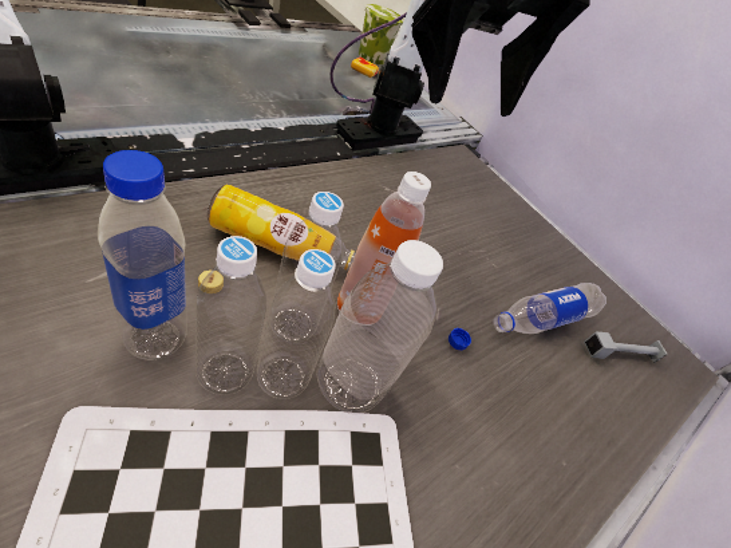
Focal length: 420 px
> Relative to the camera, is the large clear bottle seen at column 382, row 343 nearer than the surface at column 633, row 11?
yes
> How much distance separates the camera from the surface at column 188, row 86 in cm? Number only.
83.6
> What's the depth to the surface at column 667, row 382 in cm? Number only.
68.1
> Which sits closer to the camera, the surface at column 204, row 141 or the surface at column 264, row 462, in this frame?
surface at column 264, row 462
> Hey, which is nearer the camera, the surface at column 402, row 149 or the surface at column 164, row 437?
surface at column 164, row 437
